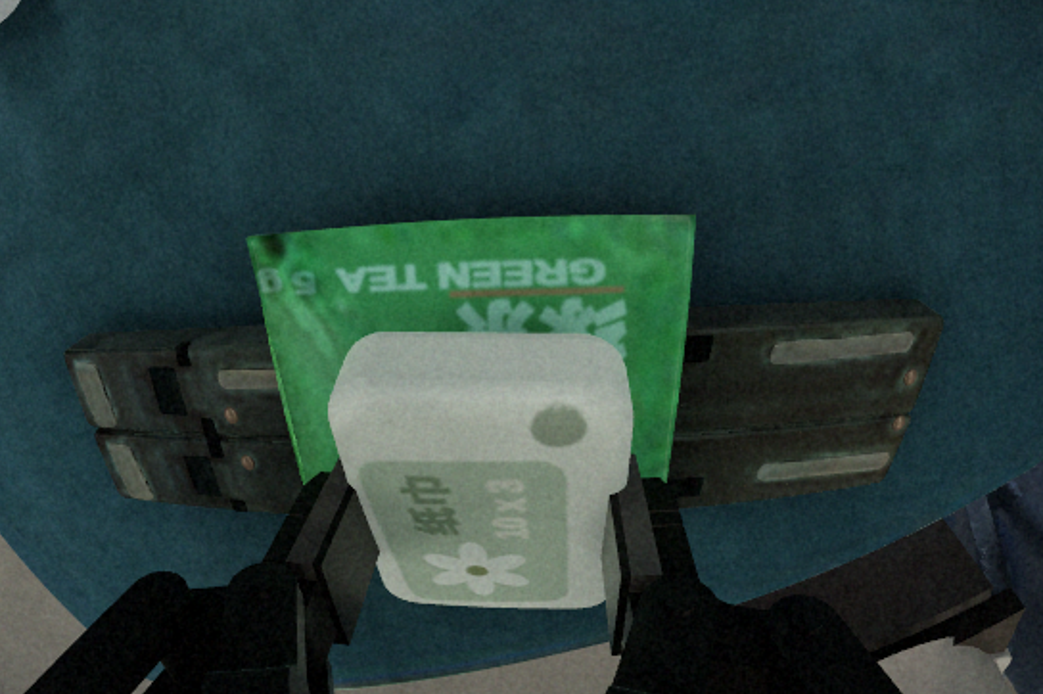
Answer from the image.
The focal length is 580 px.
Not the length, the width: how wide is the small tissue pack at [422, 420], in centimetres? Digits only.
5.2
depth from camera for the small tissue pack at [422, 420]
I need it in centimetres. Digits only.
9.1
